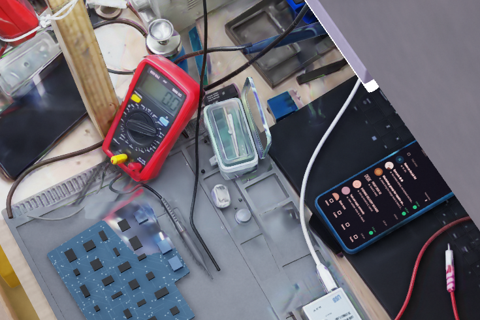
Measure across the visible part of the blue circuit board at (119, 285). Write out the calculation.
Actual size: about 12.4 cm
Edge pixels: (81, 310), (177, 250)
Size in pixels = sqrt((177 - 81)^2 + (310 - 250)^2) = 113 px
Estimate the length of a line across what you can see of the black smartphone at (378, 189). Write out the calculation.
Actual size: about 7.9 cm
Edge pixels: (366, 168), (400, 226)
Size in pixels = sqrt((400 - 366)^2 + (226 - 168)^2) = 67 px
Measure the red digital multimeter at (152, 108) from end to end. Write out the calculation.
Actual size: about 13.1 cm
Edge pixels: (118, 165), (179, 66)
Size in pixels = sqrt((179 - 118)^2 + (165 - 66)^2) = 116 px
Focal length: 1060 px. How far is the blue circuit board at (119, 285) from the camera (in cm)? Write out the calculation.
Depth = focal length * actual size / size in pixels = 1060 * 12.4 / 113 = 116.3 cm
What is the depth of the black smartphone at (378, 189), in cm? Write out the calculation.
Depth = focal length * actual size / size in pixels = 1060 * 7.9 / 67 = 125.0 cm
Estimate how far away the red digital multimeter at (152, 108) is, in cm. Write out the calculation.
Depth = focal length * actual size / size in pixels = 1060 * 13.1 / 116 = 119.7 cm
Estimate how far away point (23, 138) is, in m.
1.243
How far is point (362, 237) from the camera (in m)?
1.185
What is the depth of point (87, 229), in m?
1.202
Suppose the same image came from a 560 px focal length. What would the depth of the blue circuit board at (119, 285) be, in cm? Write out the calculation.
Depth = focal length * actual size / size in pixels = 560 * 12.4 / 113 = 61.5 cm
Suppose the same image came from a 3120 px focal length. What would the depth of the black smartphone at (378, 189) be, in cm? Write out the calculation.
Depth = focal length * actual size / size in pixels = 3120 * 7.9 / 67 = 367.9 cm
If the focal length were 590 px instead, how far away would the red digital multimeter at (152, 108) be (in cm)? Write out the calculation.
Depth = focal length * actual size / size in pixels = 590 * 13.1 / 116 = 66.6 cm
